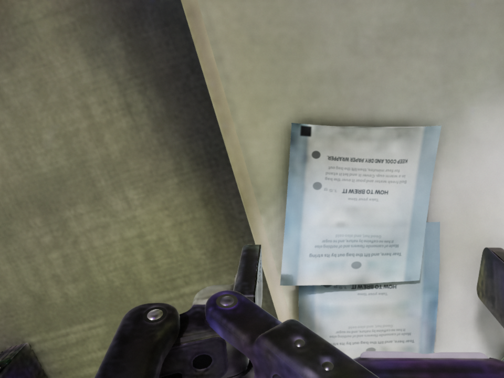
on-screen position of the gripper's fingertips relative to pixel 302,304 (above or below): above
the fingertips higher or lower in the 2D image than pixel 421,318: higher
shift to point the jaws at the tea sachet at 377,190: 0in right and 1in up
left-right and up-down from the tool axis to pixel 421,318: 1in right and 2in down
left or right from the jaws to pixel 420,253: right
